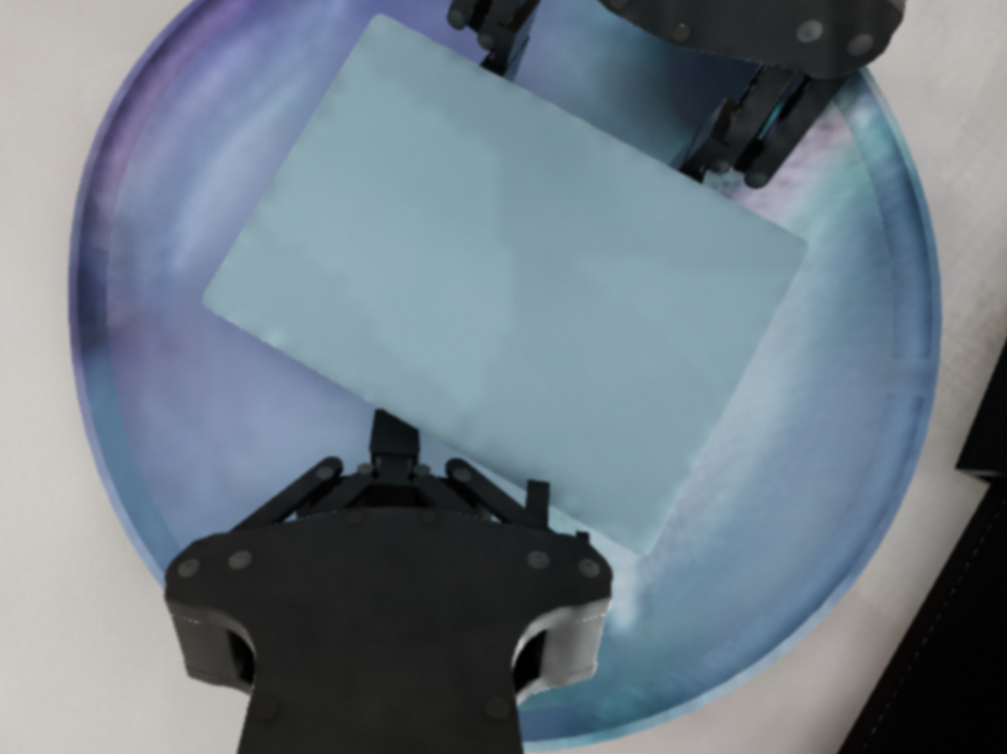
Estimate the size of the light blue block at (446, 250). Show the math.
Actual size ≈ 13.4 cm
Opposite edges: (283, 164), (730, 401)
Apparent size = √((730 - 283)² + (401 - 164)²) = 506 px
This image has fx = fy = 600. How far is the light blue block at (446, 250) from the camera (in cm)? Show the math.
Depth = focal length × actual size / apparent size = 600 × 13.4 / 506 = 15.9 cm
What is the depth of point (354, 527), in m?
0.128
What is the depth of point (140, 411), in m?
0.182
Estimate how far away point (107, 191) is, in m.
0.178
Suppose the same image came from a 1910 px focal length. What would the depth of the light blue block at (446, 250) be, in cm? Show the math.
Depth = focal length × actual size / apparent size = 1910 × 13.4 / 506 = 50.6 cm
